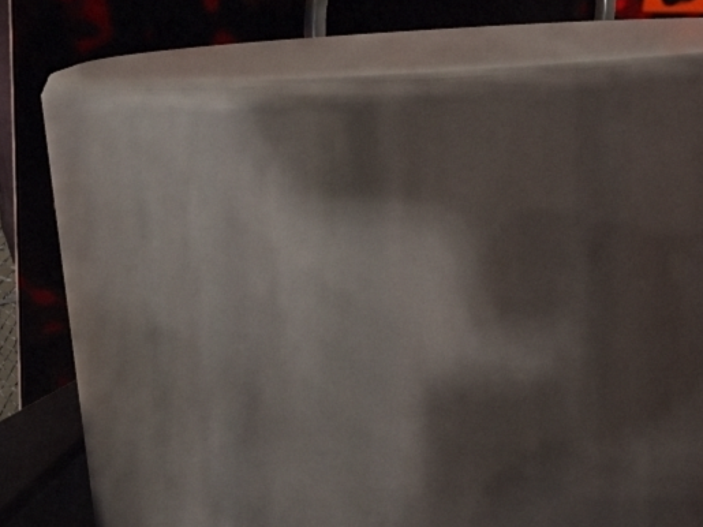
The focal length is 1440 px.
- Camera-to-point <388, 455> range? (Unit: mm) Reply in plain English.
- Around 84 mm.
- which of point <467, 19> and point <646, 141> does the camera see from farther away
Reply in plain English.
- Farther: point <467, 19>
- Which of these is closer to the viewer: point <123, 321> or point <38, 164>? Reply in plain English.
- The nearer one is point <123, 321>.
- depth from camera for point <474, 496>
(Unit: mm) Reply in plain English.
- Maybe 85 mm.
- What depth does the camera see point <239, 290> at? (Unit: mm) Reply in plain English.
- The camera is 81 mm from point <239, 290>.
